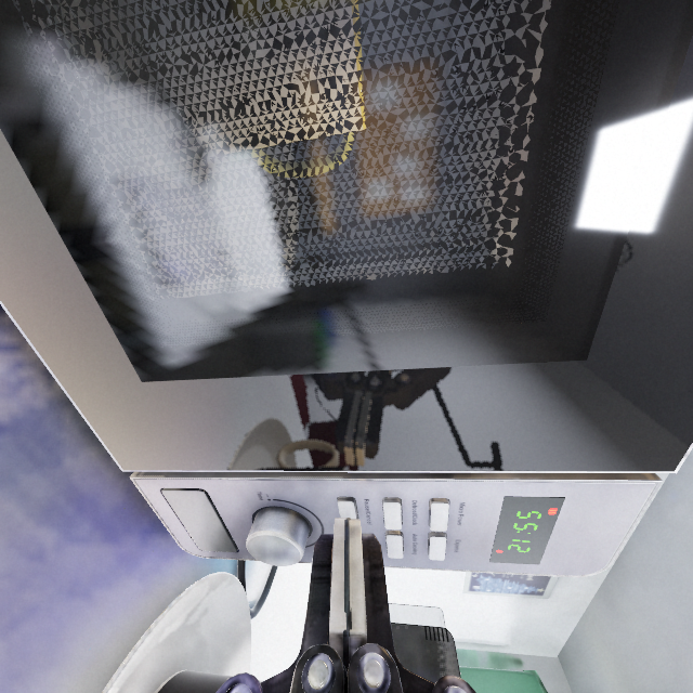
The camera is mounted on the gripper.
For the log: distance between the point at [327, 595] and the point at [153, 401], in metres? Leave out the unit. 0.096
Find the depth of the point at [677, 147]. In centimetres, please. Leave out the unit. 6.0
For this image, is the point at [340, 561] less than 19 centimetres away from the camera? yes
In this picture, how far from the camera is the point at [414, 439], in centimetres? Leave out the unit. 10.8
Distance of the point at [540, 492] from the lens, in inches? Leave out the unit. 4.5
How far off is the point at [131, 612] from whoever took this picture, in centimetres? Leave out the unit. 15.2
